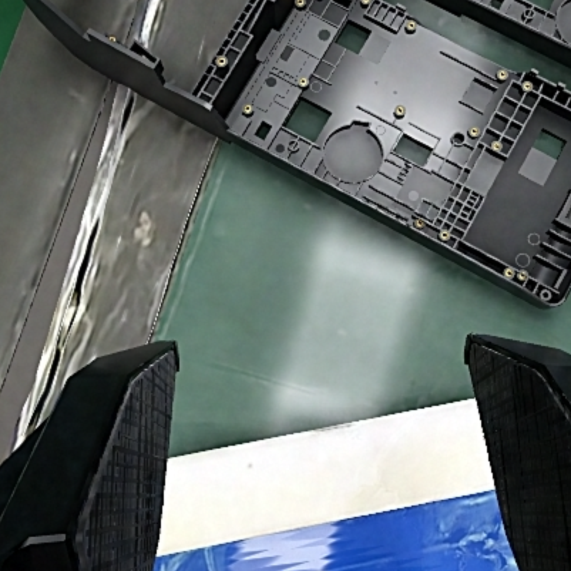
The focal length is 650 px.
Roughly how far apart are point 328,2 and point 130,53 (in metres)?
0.080

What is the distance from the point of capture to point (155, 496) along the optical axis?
0.283 feet

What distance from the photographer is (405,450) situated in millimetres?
219

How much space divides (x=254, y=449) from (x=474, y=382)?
13.1 centimetres

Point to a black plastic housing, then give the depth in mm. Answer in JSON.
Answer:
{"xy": [531, 212], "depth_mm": 238}

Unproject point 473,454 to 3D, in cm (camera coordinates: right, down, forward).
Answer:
(6.5, 5.8, 21.8)

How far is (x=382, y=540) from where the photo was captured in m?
0.215

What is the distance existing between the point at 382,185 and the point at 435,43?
5.9 cm

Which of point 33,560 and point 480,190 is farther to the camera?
point 480,190

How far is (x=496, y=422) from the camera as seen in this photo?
9.3cm

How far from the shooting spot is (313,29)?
0.822 ft

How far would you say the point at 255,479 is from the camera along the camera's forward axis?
0.719 ft

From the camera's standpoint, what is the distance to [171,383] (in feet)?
0.334

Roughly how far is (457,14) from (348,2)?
4.3 cm

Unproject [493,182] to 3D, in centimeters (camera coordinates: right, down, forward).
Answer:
(7.7, -3.7, 24.1)

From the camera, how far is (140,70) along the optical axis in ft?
0.752
